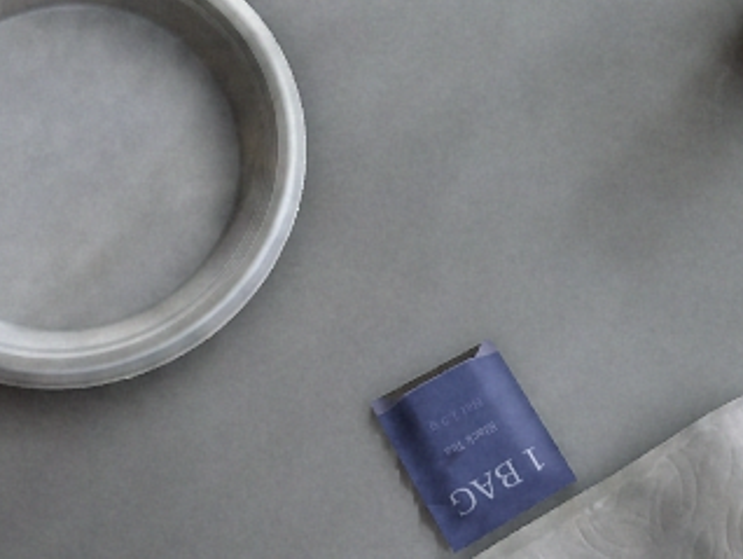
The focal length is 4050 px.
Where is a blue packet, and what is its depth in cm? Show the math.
Position in the image: (456, 431)
Endpoints: (430, 369), (515, 516)
Size in the image = sqrt((515 - 430)^2 + (516 - 369)^2) = 170 px
True size: about 8.0 cm
Distance = focal length * true size / size in the image = 4050 * 8.0 / 170 = 190.6 cm
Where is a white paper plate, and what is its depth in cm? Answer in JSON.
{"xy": [125, 188], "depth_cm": 189.9}
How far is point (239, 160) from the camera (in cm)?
190.5
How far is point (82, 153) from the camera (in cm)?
190.6
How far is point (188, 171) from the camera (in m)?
1.903
